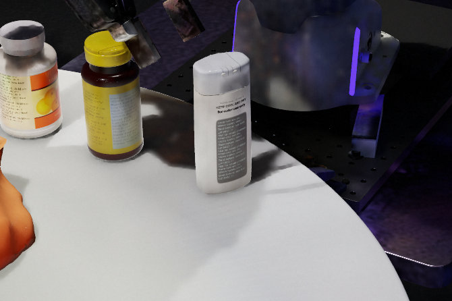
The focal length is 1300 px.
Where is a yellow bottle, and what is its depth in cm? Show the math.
Location: (110, 104)
Edges: (84, 112), (140, 108)
Size in the image = √((140 - 84)² + (112 - 108)²) = 56 px
True size ≈ 4.9 cm
Distance from the camera = focal length · true size / size in the image = 1300 · 4.9 / 56 = 113.8 cm
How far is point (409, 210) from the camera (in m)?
1.304
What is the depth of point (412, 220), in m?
1.288
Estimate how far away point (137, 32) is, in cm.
101.1
